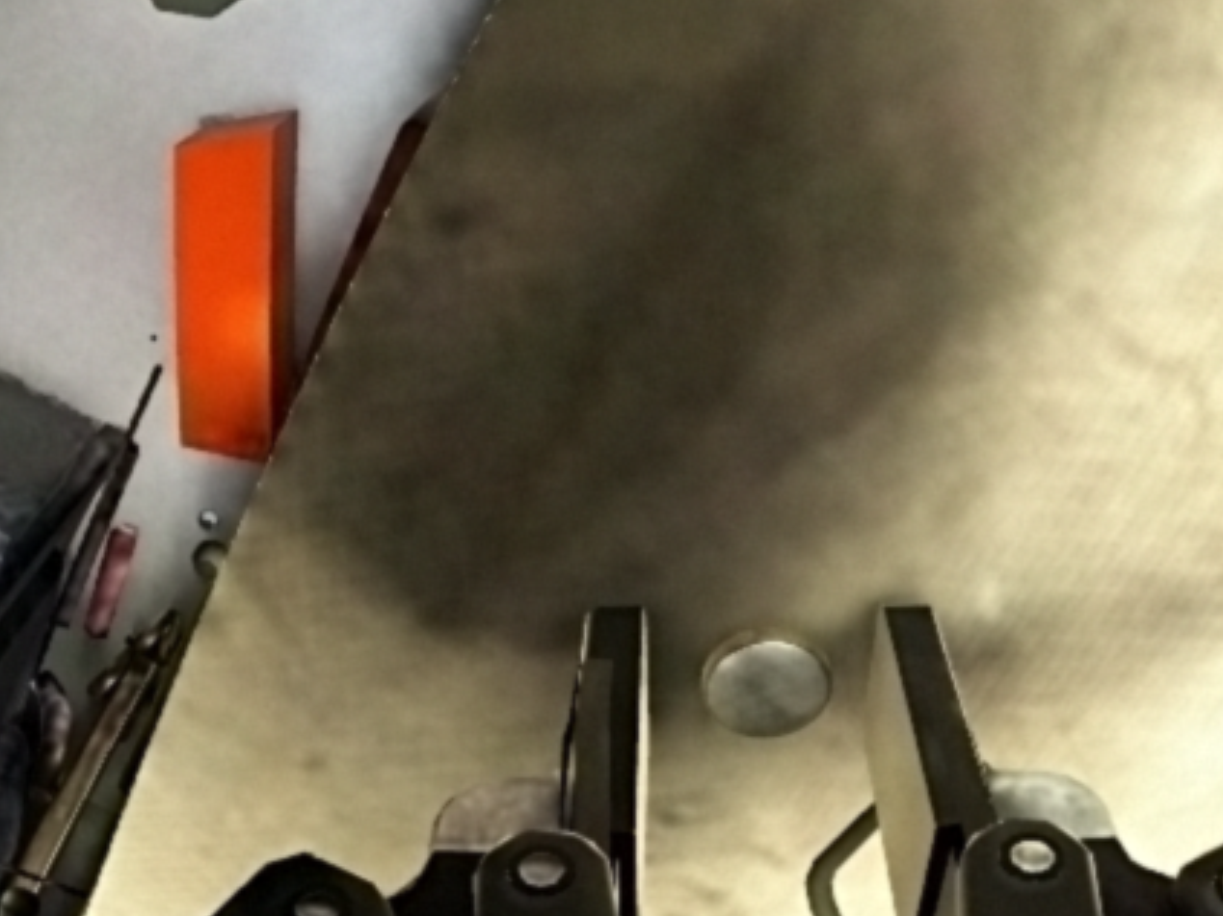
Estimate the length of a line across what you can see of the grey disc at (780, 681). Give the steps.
True size ≈ 1.5 cm
Edge pixels: (703, 681), (831, 681)
Size in the image = 831 - 703 = 128 px
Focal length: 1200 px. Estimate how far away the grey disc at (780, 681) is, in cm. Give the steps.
Distance from the camera = focal length × true size / size in the image = 1200 × 1.5 / 128 = 14.1 cm
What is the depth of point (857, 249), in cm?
11.9
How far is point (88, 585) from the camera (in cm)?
122.7
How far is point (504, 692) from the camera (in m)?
0.142
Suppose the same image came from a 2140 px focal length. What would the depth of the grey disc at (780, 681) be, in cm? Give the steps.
Distance from the camera = focal length × true size / size in the image = 2140 × 1.5 / 128 = 25.1 cm
